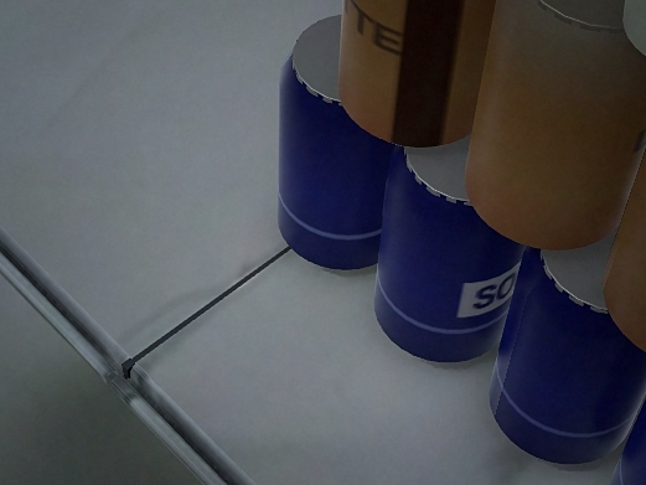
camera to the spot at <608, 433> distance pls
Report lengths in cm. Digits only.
57.7
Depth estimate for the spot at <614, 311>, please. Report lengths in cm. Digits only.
49.3
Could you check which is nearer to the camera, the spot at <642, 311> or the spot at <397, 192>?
spot at <642, 311>
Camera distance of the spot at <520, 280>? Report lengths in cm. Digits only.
53.9
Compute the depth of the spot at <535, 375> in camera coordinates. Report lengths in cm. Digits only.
55.3
